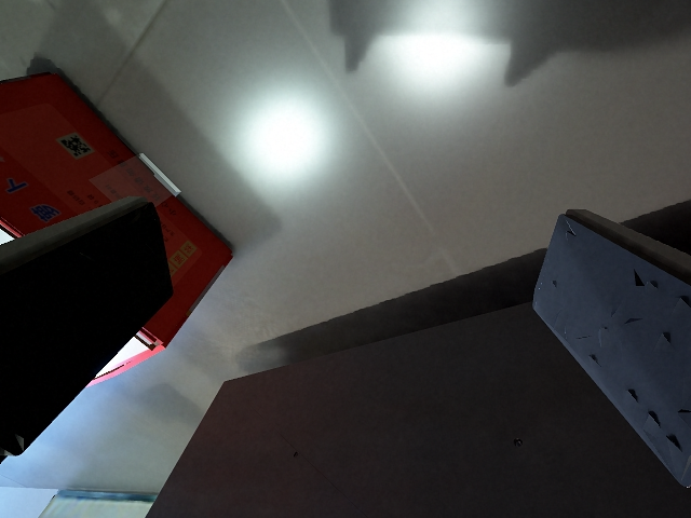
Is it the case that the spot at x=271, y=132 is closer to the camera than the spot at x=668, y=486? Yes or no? No.
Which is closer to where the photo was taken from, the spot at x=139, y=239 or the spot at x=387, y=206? The spot at x=139, y=239.
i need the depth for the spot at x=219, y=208 0.330m.
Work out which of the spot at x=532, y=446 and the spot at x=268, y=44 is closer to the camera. The spot at x=532, y=446.
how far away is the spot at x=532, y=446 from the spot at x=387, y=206 0.187m.
